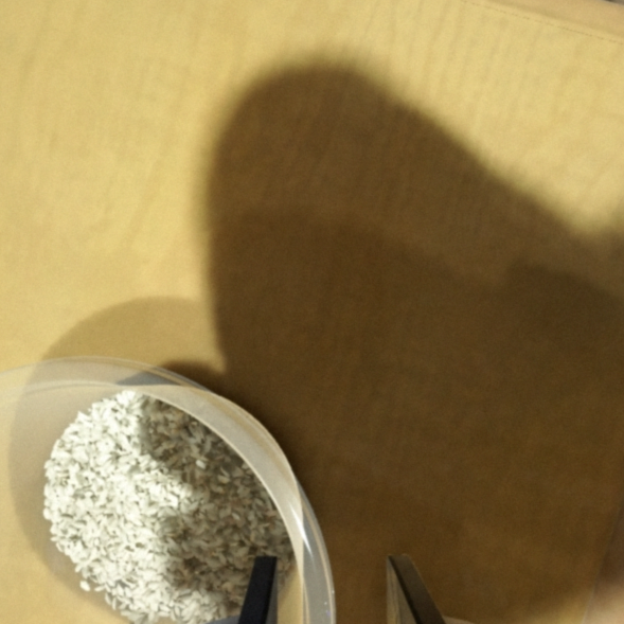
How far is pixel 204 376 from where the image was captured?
0.592 ft

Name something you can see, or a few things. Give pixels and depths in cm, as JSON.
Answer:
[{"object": "white flakes", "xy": [84, 476], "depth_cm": 16.3}]

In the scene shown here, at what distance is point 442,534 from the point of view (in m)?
0.168

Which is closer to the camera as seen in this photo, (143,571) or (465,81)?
(143,571)

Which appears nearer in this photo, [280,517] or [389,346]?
[280,517]

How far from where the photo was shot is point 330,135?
191 mm

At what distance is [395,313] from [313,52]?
0.129 metres

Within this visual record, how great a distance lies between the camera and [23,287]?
0.619ft

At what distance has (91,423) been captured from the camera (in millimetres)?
159

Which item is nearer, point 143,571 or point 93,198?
point 143,571

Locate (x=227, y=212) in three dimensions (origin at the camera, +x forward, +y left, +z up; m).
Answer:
(0.189, 0.040, 0.046)

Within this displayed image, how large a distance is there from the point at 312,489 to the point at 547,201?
0.166 metres

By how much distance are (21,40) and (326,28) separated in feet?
0.494

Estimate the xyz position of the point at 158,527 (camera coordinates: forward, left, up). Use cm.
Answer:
(15.9, 6.4, -9.0)

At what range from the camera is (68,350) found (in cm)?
18.5

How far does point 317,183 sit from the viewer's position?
188 millimetres

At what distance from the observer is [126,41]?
0.200 meters

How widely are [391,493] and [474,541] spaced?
4.0cm
